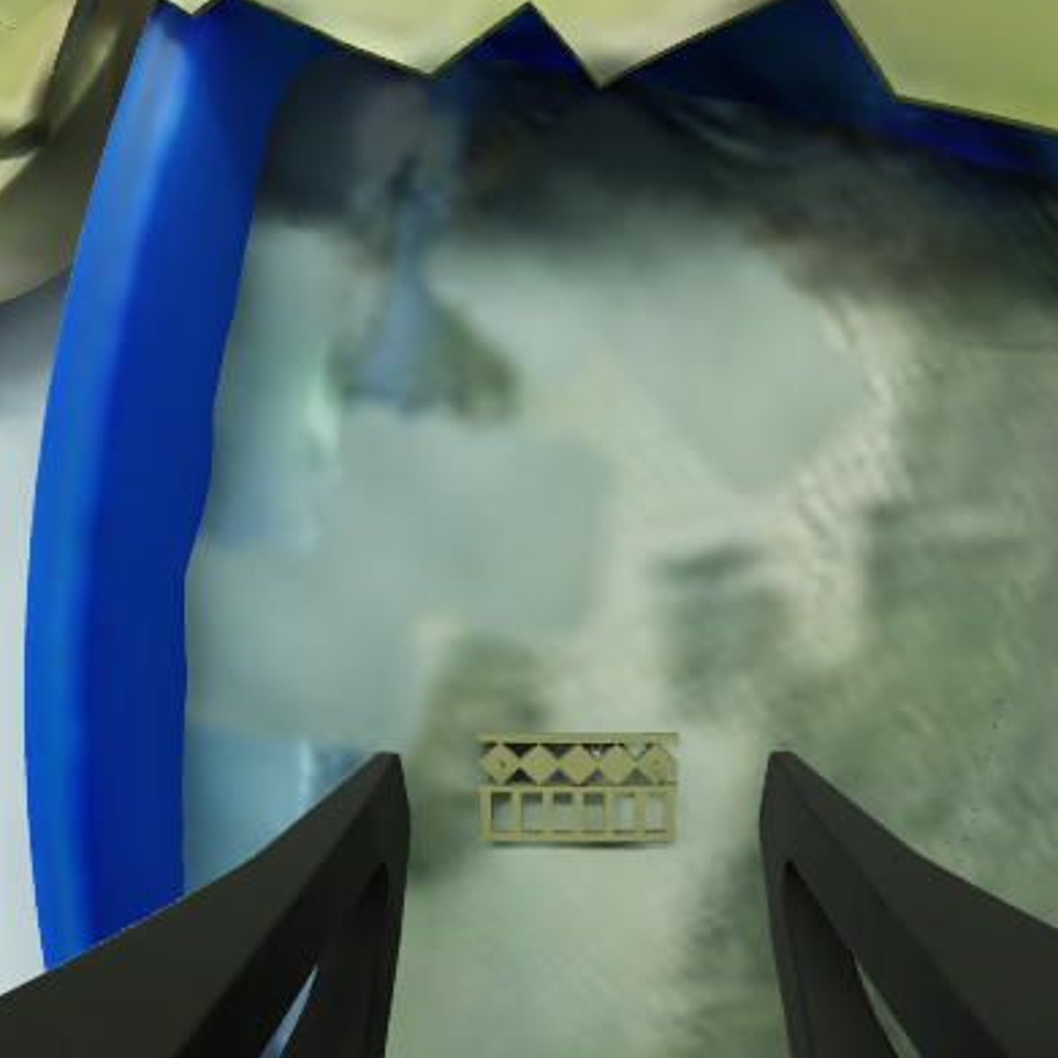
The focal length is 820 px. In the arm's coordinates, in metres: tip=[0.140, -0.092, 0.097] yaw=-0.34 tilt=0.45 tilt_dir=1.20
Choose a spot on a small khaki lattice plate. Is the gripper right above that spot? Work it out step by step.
Small khaki lattice plate: at (546, 760)
Going straight down, the gripper lands at: (584, 776)
Offset right in the picture ≈ -0.005 m
Offset up in the picture ≈ 0.002 m
Picture right, in the arm's axes = (cos(yaw), sin(yaw)) = (cos(-0.34), sin(-0.34)) = (0.943, -0.333)
Picture up, in the arm's axes = (-sin(yaw), cos(yaw)) = (0.333, 0.943)
Move = offset right × picture right + offset up × picture up = -0.005 × (0.943, -0.333) + 0.002 × (0.333, 0.943) = (-0.004, 0.004) m
Goal = tip + move = (0.140, -0.092) + (-0.004, 0.004) = (0.136, -0.088) m
Distance to move = √((-0.004)² + 0.004²) = 0.006 m
Lined up (within 0.02 m)? 0.006 < 0.02, so yes
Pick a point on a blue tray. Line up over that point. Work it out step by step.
Blue tray: at (158, 316)
Going straight down, the gripper lands at: (584, 776)
Offset right in the picture ≈ -0.057 m
Offset up in the picture ≈ 0.063 m
Picture right, in the arm's axes = (cos(yaw), sin(yaw)) = (cos(-0.34), sin(-0.34)) = (0.943, -0.333)
Picture up, in the arm's axes = (-sin(yaw), cos(yaw)) = (0.333, 0.943)
Move = offset right × picture right + offset up × picture up = -0.057 × (0.943, -0.333) + 0.063 × (0.333, 0.943) = (-0.033, 0.078) m
Goal = tip + move = (0.140, -0.092) + (-0.033, 0.078) = (0.107, -0.014) m
Distance to move = √((-0.033)² + 0.078²) = 0.085 m
Lined up already (within 0.02 m)? 0.085 ≥ 0.02, so no
